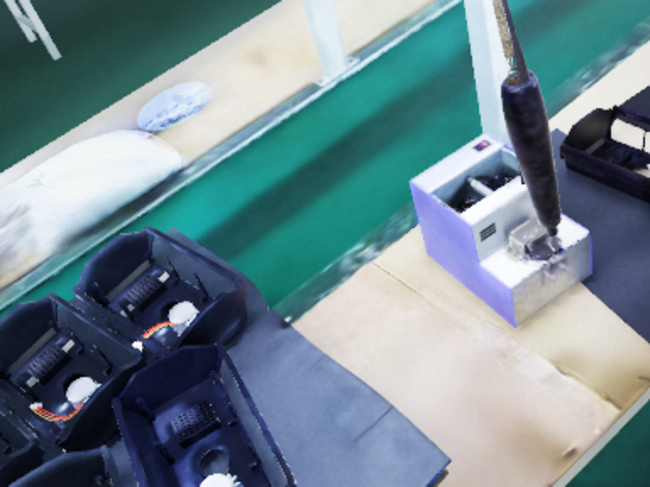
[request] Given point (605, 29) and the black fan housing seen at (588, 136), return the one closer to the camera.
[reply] the black fan housing seen at (588, 136)
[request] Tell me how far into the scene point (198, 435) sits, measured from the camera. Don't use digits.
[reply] sixty-six centimetres
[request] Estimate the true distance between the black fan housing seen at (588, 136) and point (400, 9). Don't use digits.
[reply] sixty-five centimetres
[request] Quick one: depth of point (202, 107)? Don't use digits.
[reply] one hundred forty-one centimetres
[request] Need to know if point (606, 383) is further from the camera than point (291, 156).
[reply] no
